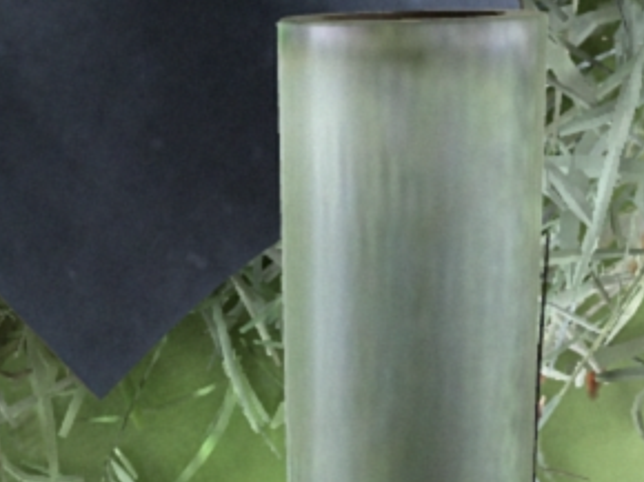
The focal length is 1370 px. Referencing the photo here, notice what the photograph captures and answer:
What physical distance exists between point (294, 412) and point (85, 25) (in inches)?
4.12

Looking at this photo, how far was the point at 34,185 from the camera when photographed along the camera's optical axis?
248 millimetres

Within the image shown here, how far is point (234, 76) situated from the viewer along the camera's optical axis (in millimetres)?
259

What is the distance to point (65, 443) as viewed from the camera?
11.63 inches

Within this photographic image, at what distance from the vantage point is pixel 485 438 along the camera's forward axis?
0.165 metres

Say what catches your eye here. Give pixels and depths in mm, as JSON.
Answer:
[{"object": "pale green bamboo tube", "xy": [369, 303], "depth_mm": 160}]

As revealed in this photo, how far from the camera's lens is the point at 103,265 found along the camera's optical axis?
0.254 m

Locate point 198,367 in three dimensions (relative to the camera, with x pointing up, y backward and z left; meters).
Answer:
(-0.027, -0.289, 0.026)

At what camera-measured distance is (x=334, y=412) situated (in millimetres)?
166

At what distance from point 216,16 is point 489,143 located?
109 millimetres

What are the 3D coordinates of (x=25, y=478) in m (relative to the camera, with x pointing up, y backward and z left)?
(-0.051, -0.296, 0.063)

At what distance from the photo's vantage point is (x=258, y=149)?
26.3 cm

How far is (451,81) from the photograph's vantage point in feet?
0.504
